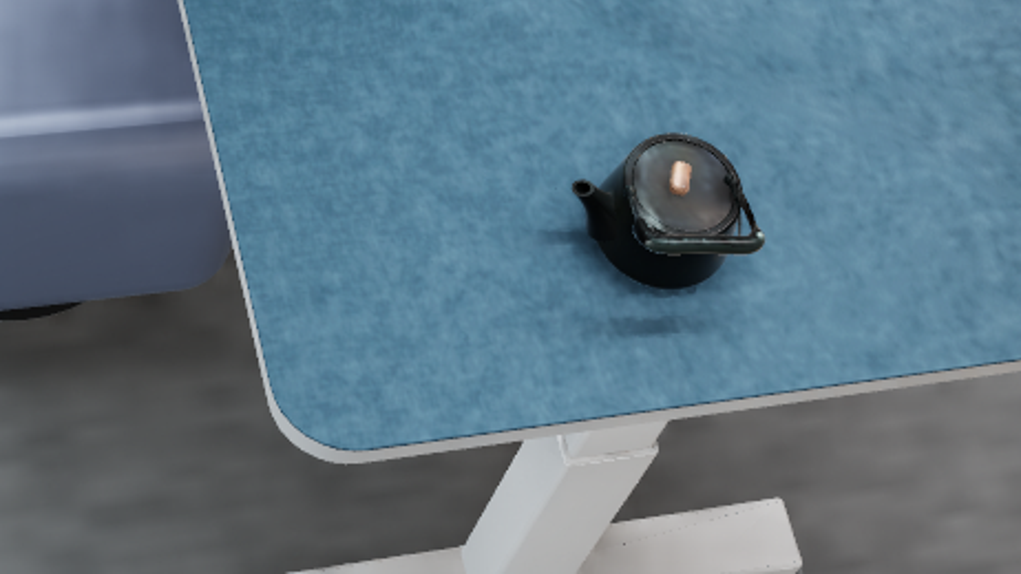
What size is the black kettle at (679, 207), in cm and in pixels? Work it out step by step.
True size ~ 9.8 cm
Opposite edges: (603, 251), (737, 174)
Size in pixels = sqrt((737 - 603)**2 + (251 - 174)**2) = 155 px
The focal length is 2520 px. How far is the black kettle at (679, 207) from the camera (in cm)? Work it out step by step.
Distance = focal length * true size / size in pixels = 2520 * 9.8 / 155 = 159.3 cm
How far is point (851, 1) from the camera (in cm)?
175.9
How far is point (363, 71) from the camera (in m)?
1.627
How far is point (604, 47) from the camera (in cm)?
168.5
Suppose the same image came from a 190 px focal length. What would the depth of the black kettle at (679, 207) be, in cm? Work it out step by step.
Distance = focal length * true size / size in pixels = 190 * 9.8 / 155 = 12.0 cm
